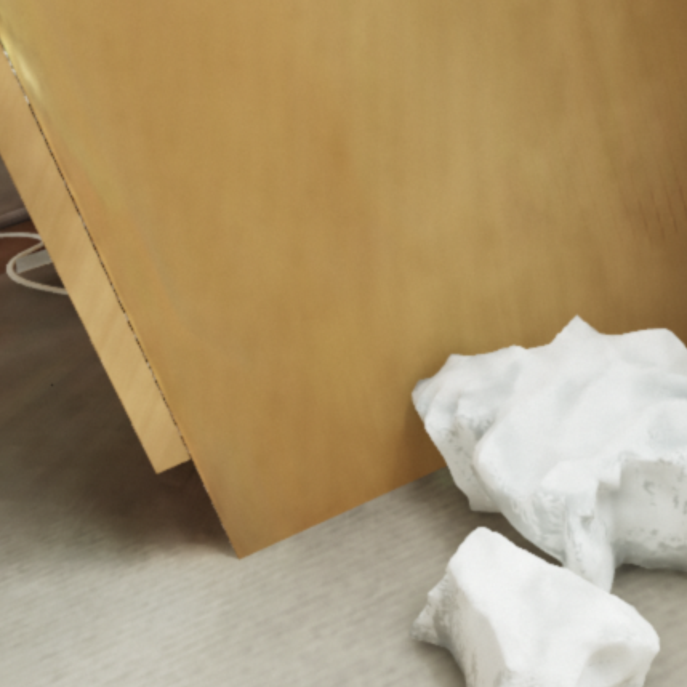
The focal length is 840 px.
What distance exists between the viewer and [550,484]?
1.106ft

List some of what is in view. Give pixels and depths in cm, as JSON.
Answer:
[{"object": "large crumpled white tissue", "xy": [630, 412], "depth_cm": 34.7}, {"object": "small crumpled white tissue", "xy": [497, 607], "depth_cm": 30.1}]

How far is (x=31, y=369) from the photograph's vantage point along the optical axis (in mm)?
752

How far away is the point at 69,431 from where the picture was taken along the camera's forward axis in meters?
0.633

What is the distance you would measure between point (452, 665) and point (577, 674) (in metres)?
0.078

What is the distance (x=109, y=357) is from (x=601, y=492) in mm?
228

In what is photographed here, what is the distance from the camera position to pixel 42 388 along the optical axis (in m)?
0.711

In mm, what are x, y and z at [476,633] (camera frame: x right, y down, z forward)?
(52, 113, 315)

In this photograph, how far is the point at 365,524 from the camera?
45.2cm

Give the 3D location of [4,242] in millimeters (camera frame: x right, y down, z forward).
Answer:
(-442, -127, 1161)

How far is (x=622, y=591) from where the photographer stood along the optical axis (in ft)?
1.197

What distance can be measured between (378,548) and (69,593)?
17.5cm

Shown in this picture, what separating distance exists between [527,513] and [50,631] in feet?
0.857

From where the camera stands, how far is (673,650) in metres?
0.330

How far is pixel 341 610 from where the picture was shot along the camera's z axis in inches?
15.70
